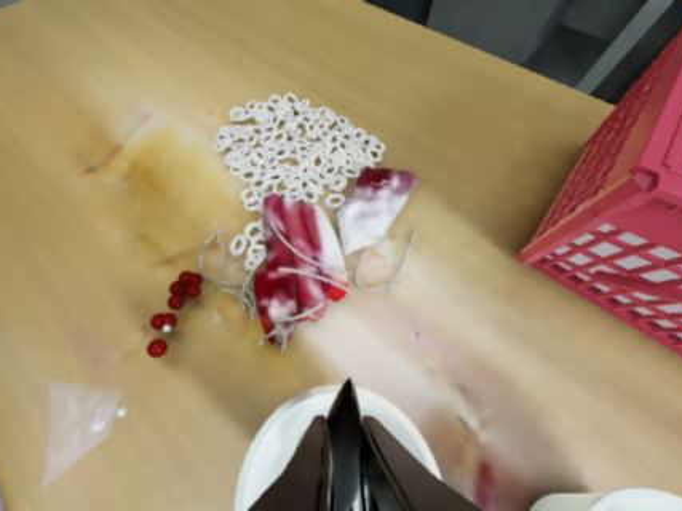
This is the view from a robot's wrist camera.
Compute the norm of the vector from the spot at pixel (309, 138) to the white chain links near (353, 150).
(A) 0.050 m
(B) 0.032 m
(A) 0.050 m
Order the white chain links near (353, 150) and the translucent plastic bag near (66, 428) by distance to the camera: which is closest?
(A) the translucent plastic bag
(B) the white chain links
(A) the translucent plastic bag
Quick one: the spot at pixel (53, 235) or the red beads near (178, 291), which is farther out from the camera?
(A) the spot at pixel (53, 235)
(B) the red beads near (178, 291)
(A) the spot at pixel (53, 235)
What is the distance between the camera and the spot at pixel (309, 138)?
(A) 0.130 m
(B) 0.281 m
(C) 0.606 m
(B) 0.281 m
Estimate the camera's range to the spot at pixel (401, 146).
(A) 0.284 m
(B) 0.075 m
(C) 0.146 m
(A) 0.284 m
